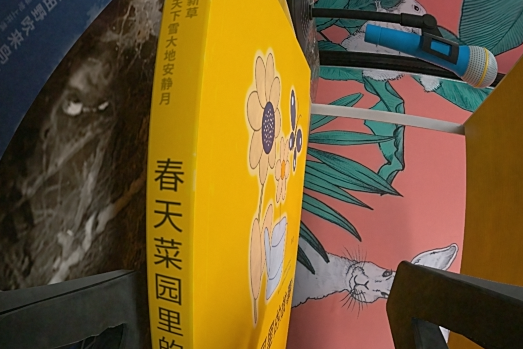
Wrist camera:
[request] Robot, is the blue microphone at (477, 63) under 70 cm from your finger tips? Write 1 for yes and 0 for no.
[reply] 1
[request] How far is the yellow book at (237, 259) from the end of the gripper fingers (centimetres)?
[reply] ~1.3 cm
[request] How much lateral travel brings the tool tip in line with point (521, 169) (centimetres)?
[reply] 16.8 cm right
[request] To point my fingers straight at point (521, 169), up or down in my image?
[reply] up
[request] What is the remaining forward travel for the fingers to reach point (521, 169) (centimetres)?
[reply] ~7.9 cm
